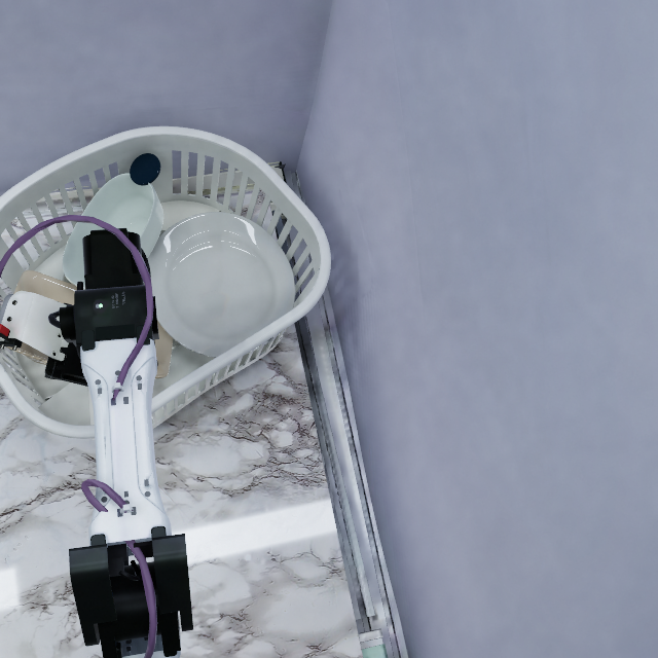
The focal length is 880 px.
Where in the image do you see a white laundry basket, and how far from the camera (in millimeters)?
(173, 395), 980 millimeters

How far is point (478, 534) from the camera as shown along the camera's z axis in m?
0.807

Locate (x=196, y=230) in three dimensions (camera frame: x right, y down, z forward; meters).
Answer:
(-0.177, -0.131, 1.178)

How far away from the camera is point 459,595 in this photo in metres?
0.890

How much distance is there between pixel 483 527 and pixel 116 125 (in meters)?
0.693

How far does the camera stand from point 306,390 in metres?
1.174

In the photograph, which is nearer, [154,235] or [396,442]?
[396,442]

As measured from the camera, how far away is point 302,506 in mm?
1118

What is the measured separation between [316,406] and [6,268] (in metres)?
0.434

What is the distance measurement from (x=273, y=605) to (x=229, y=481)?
160 mm

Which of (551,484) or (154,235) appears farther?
(154,235)

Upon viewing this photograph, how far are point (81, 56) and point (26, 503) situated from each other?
0.534 metres

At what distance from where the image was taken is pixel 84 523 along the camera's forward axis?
42.30 inches

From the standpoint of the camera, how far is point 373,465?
114.6cm

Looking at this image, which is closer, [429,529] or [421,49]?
[421,49]

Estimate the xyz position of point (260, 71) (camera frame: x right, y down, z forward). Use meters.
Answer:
(-0.085, -0.319, 1.091)

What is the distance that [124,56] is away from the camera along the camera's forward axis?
1.011 metres

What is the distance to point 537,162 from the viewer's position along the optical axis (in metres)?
0.578
